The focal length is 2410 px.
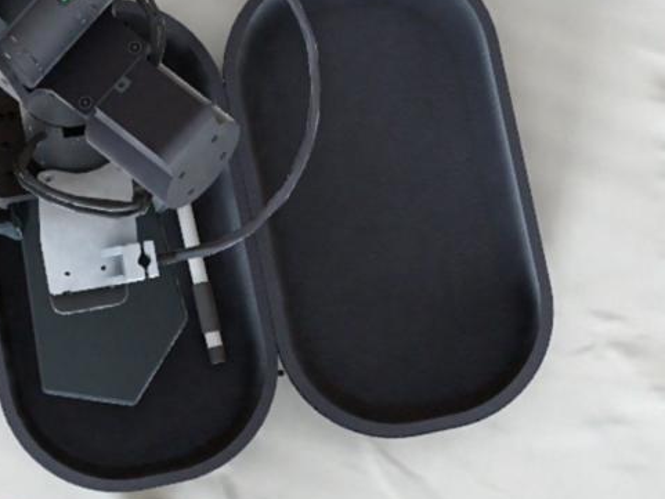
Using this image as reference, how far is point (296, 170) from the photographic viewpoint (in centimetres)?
133.7

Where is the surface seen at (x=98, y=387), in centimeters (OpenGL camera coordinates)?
(-13.8, -8.1, -141.7)

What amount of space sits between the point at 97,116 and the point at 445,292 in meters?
0.33

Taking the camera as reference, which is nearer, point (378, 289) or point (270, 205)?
point (270, 205)

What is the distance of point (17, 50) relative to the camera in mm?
1178

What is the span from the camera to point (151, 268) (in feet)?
4.25

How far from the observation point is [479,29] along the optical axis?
1482mm

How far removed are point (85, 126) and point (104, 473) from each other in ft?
0.85

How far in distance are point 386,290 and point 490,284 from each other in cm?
6.5

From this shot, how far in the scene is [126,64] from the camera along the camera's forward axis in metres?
1.23

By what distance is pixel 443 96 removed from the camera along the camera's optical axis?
4.948 ft

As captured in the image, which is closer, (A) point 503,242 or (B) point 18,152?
(B) point 18,152

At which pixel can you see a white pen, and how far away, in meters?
(199, 270), 1.482 meters

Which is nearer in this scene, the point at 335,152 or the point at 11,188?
the point at 11,188

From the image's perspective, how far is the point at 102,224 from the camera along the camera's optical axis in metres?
1.32

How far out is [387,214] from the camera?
1500 mm

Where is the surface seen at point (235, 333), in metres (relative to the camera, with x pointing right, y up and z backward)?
(-0.060, -0.052, -1.489)

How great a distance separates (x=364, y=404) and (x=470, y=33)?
0.786ft
